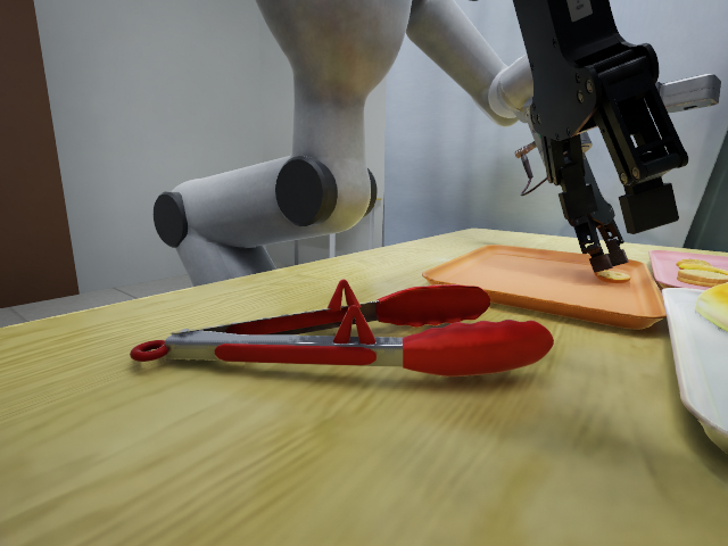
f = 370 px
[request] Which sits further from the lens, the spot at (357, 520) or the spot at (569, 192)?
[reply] The spot at (569, 192)
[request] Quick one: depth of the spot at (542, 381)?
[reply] 0.217 m
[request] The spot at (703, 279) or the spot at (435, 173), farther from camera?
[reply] The spot at (435, 173)
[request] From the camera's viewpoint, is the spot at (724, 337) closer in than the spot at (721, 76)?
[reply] Yes
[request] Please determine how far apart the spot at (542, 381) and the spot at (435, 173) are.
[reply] 0.964 m
